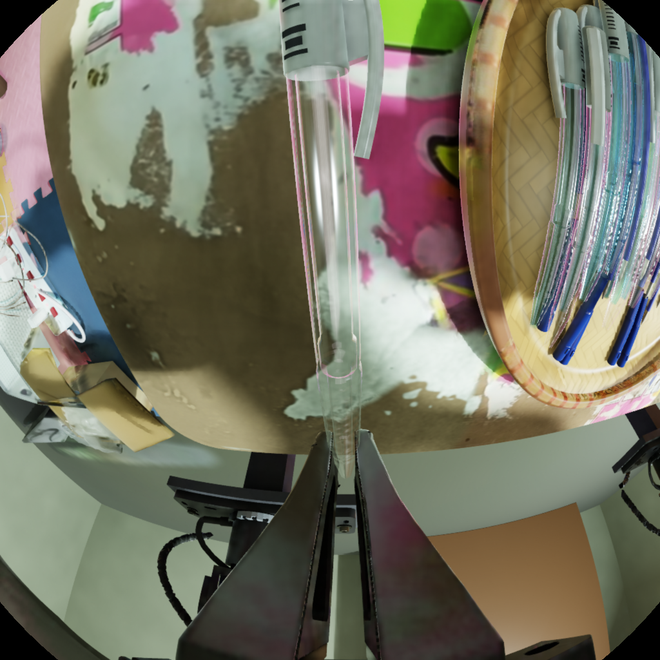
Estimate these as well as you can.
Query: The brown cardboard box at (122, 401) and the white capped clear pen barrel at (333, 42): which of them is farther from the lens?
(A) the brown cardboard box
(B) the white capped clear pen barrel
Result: A
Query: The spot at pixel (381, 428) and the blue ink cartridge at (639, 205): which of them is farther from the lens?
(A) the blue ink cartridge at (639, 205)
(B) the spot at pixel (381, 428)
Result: B
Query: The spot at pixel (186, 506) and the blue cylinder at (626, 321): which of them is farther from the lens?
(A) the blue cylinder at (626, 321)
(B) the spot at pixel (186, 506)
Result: B
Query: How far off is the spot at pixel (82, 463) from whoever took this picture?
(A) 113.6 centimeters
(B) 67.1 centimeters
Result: A
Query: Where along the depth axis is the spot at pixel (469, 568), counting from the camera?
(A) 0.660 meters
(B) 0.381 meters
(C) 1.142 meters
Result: C
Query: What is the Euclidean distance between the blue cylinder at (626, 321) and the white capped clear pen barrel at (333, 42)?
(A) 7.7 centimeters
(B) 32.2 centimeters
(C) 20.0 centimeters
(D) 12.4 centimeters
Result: C
